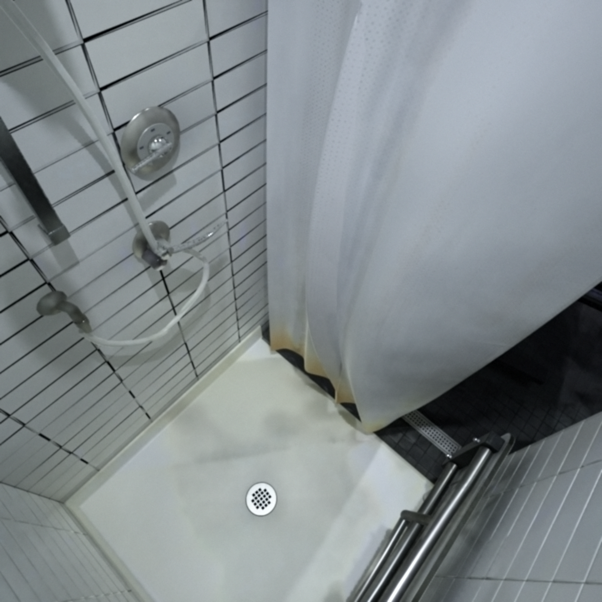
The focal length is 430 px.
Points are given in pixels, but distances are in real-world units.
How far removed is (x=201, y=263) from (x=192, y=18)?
0.618m

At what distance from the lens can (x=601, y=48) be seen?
1.359 feet

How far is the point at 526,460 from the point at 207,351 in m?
1.077

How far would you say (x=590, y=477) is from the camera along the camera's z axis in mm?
731

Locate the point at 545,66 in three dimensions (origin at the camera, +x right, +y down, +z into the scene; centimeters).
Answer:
(25.0, -24.0, 44.2)

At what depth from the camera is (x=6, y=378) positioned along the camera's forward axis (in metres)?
0.902

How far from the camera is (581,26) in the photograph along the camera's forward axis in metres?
0.407

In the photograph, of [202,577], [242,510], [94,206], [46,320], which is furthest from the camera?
[242,510]

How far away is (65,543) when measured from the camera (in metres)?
1.167

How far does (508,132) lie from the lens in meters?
0.507

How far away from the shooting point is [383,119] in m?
0.635

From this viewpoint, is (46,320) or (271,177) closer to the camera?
(46,320)

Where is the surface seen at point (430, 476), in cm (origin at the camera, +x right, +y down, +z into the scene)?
(49.9, 67.9, 167.4)

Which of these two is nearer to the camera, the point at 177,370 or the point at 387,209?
the point at 387,209

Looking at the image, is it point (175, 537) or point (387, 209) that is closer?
point (387, 209)

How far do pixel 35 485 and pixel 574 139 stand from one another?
1.498 m

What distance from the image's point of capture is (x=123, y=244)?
92.8cm

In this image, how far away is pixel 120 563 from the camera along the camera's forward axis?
4.680ft

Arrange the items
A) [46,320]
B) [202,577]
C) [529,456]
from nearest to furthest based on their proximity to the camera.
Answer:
[46,320]
[529,456]
[202,577]

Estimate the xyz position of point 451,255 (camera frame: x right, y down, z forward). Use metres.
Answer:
(0.242, -0.074, 0.696)

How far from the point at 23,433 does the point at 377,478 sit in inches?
46.95

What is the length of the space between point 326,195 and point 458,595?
826mm

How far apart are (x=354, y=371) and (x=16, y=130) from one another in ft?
3.008
